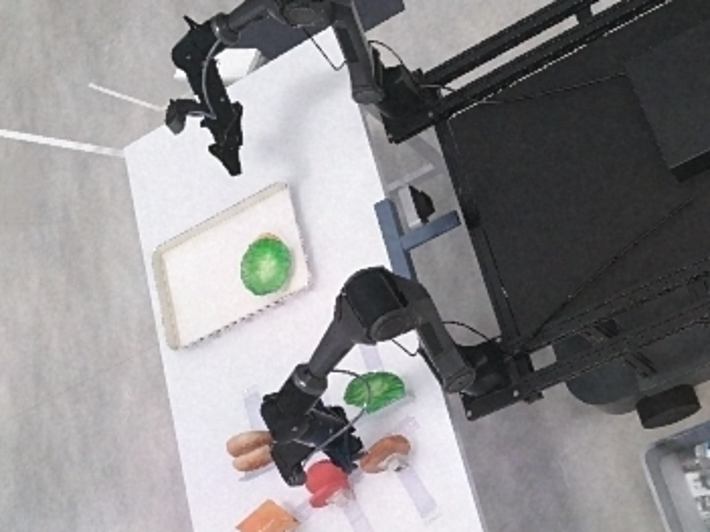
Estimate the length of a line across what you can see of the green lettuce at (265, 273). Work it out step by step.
True size ≈ 12.2 cm
Edges: (265, 236), (265, 295)
Size in pixels = 295 − 236 = 59 px
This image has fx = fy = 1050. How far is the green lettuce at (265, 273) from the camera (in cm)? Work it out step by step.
Distance = focal length × true size / size in pixels = 1050 × 12.2 / 59 = 217.1 cm
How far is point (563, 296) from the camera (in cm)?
187.8
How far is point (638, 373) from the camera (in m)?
2.208
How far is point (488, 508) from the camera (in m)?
2.614
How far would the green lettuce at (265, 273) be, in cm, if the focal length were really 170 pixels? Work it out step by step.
Distance = focal length × true size / size in pixels = 170 × 12.2 / 59 = 35.2 cm
